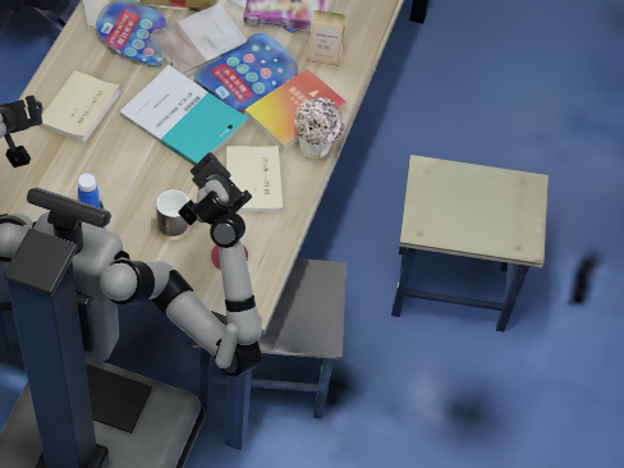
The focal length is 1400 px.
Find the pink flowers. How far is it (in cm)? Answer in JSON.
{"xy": [326, 119], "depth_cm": 351.0}
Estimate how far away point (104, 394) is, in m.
3.828
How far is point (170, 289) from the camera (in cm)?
309.1
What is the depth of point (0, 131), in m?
3.058
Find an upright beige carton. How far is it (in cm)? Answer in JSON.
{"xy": [320, 35], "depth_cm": 371.8}
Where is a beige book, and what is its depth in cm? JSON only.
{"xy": [67, 113], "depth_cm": 364.9}
